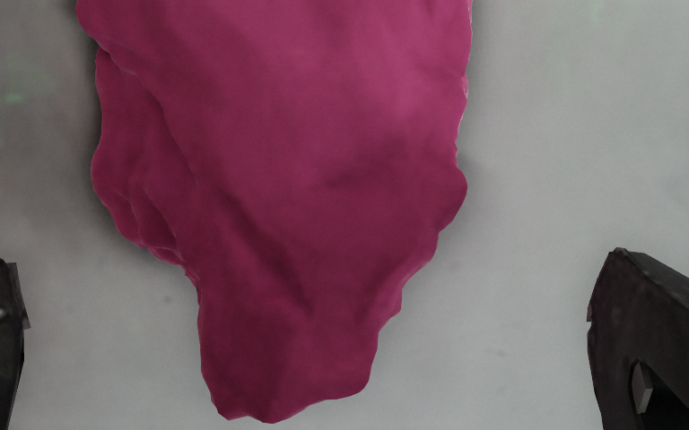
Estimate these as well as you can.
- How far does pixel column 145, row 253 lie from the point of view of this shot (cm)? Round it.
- Depth: 12 centimeters.
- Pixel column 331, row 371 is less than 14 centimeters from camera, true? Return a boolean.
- true
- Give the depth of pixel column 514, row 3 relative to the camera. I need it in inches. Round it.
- 4 inches or so.
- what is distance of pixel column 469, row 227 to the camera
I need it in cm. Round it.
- 12 centimeters.
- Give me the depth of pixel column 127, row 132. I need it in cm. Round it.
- Maybe 10 centimeters.
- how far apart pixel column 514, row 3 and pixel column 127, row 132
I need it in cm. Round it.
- I get 6 centimeters.
